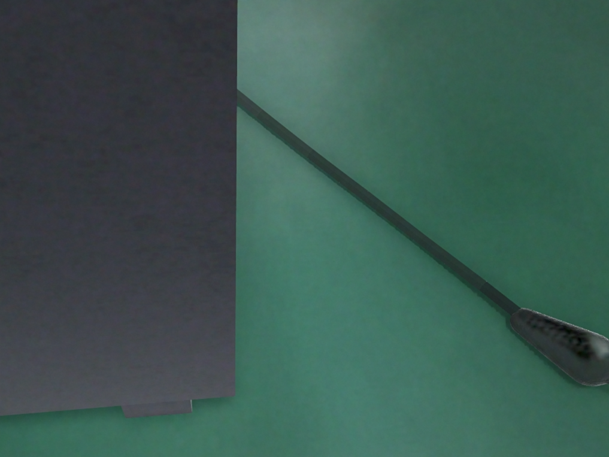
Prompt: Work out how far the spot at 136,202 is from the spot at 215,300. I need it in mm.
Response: Straight line: 60 mm.

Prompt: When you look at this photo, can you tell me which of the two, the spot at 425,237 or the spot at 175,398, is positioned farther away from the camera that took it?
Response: The spot at 425,237, I'd say.

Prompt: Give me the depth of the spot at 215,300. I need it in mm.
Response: 236 mm, roughly.

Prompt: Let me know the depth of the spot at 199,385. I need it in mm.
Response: Roughly 297 mm.

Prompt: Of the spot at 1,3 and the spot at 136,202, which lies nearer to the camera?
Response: The spot at 1,3 is in front.

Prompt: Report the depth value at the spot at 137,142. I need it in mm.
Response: Approximately 167 mm.

